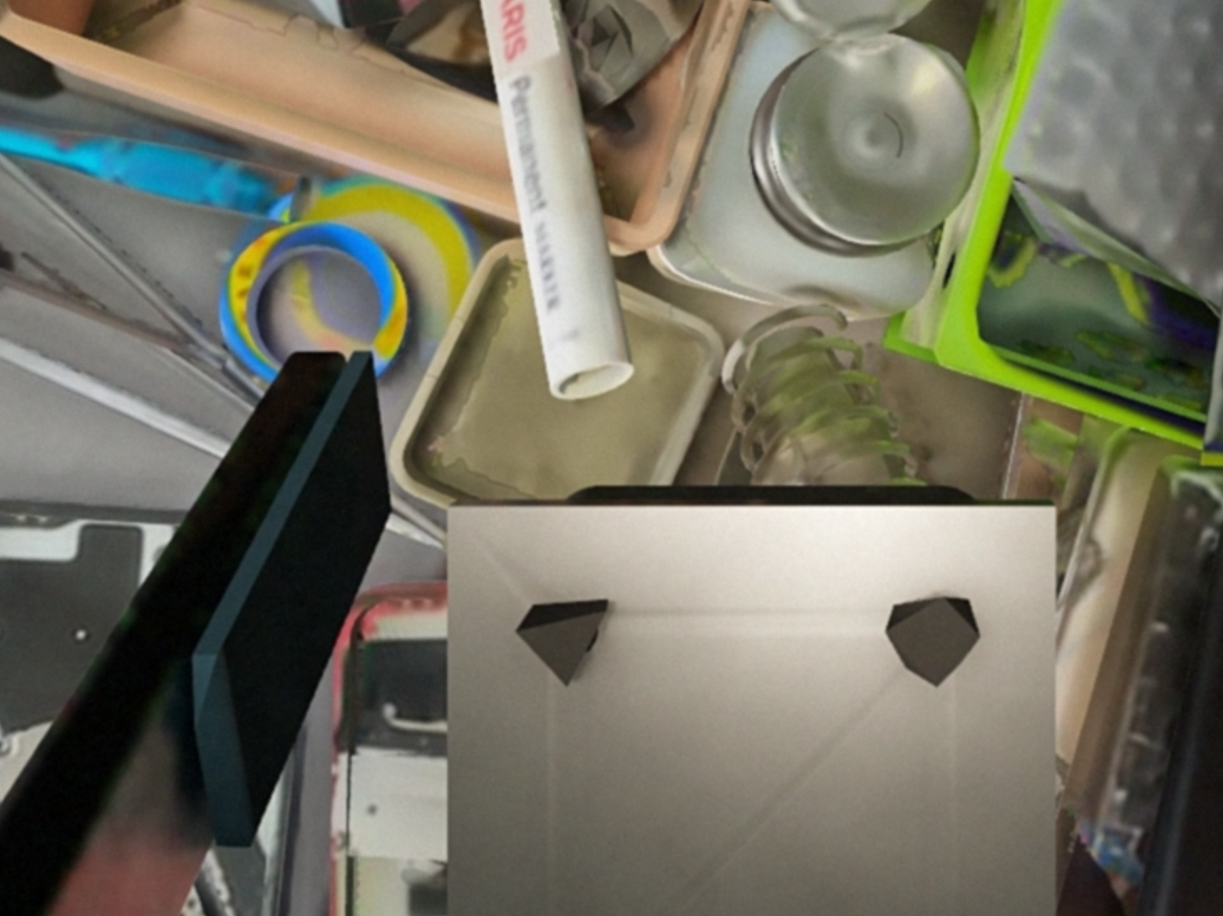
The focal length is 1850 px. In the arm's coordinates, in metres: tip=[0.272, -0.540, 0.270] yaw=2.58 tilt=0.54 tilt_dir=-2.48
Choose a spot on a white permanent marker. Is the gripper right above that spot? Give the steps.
White permanent marker: at (567, 280)
Spot straight below the gripper: (657, 405)
Gap right in the picture ≈ -0.022 m
Gap up in the picture ≈ 0.023 m
Picture right, in the arm's axes = (cos(yaw), sin(yaw)) = (cos(2.58), sin(2.58)) = (-0.846, 0.533)
Picture up, in the arm's axes = (-sin(yaw), cos(yaw)) = (-0.533, -0.846)
Move = gap right × picture right + gap up × picture up = -0.022 × (-0.846, 0.533) + 0.023 × (-0.533, -0.846) = (0.006, -0.031) m
New position = tip + move = (0.272, -0.540) + (0.006, -0.031) = (0.278, -0.571) m
Distance to move = √(0.006² + (-0.031)²) = 0.032 m
Lined up (within 0.02 m)? 0.032 ≥ 0.02, so no
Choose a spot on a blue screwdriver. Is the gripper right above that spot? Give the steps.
Blue screwdriver: at (223, 190)
Spot straight below the gripper: (657, 405)
Gap right in the picture ≈ -0.087 m
Gap up in the picture ≈ 0.043 m
Picture right, in the arm's axes = (cos(yaw), sin(yaw)) = (cos(2.58), sin(2.58)) = (-0.846, 0.533)
Picture up, in the arm's axes = (-sin(yaw), cos(yaw)) = (-0.533, -0.846)
Move = gap right × picture right + gap up × picture up = -0.087 × (-0.846, 0.533) + 0.043 × (-0.533, -0.846) = (0.051, -0.083) m
New position = tip + move = (0.272, -0.540) + (0.051, -0.083) = (0.323, -0.623) m
Distance to move = √(0.051² + (-0.083)²) = 0.097 m
Lined up (within 0.02 m)? 0.097 ≥ 0.02, so no
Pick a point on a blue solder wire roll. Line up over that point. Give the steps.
Blue solder wire roll: at (330, 236)
Spot straight below the gripper: (657, 405)
Gap right in the picture ≈ -0.066 m
Gap up in the picture ≈ 0.034 m
Picture right, in the arm's axes = (cos(yaw), sin(yaw)) = (cos(2.58), sin(2.58)) = (-0.846, 0.533)
Picture up, in the arm's axes = (-sin(yaw), cos(yaw)) = (-0.533, -0.846)
Move = gap right × picture right + gap up × picture up = -0.066 × (-0.846, 0.533) + 0.034 × (-0.533, -0.846) = (0.038, -0.064) m
New position = tip + move = (0.272, -0.540) + (0.038, -0.064) = (0.310, -0.604) m
Distance to move = √(0.038² + (-0.064)²) = 0.074 m
Lined up already (within 0.02 m)? 0.074 ≥ 0.02, so no
